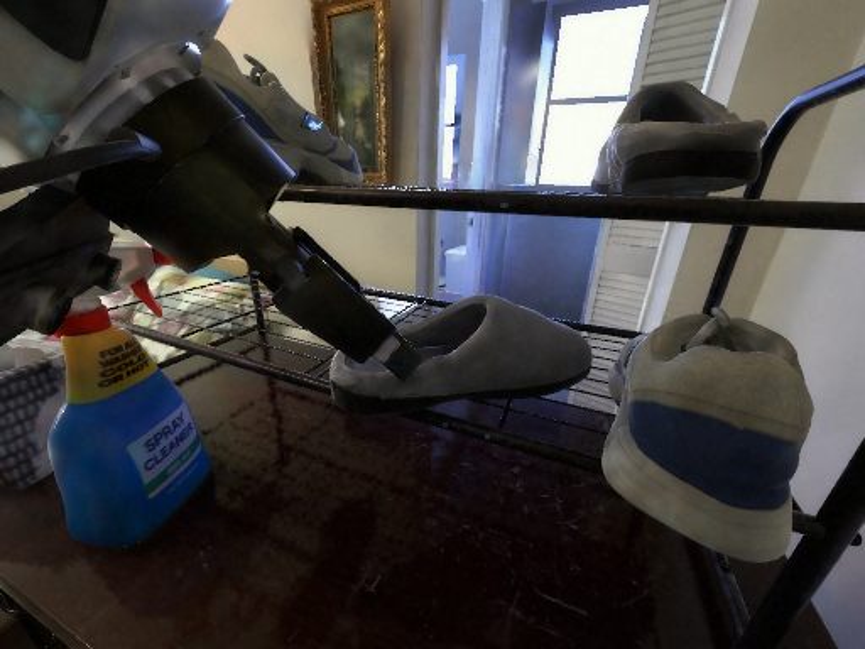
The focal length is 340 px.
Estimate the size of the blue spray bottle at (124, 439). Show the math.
True size ≈ 19.6 cm
Edge pixels: (97, 333), (149, 534)
Size in the image = √((149 - 97)² + (534 - 333)²) = 208 px
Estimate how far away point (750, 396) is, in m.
0.157
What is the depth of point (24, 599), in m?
0.280
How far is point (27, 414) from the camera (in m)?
0.372
